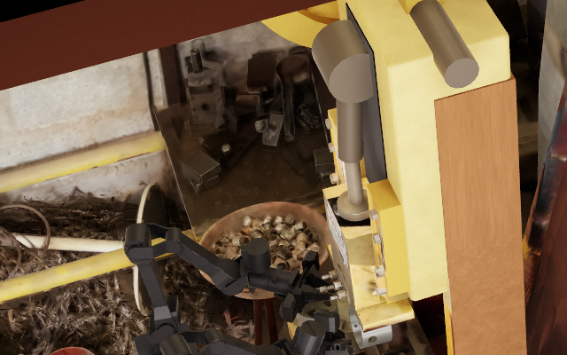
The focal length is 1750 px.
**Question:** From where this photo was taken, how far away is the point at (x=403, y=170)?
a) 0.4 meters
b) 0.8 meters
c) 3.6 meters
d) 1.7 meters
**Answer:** c

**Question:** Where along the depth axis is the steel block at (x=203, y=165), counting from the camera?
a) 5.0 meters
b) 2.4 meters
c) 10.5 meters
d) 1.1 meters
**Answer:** a

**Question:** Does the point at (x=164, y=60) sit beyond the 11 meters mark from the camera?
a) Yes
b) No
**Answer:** b

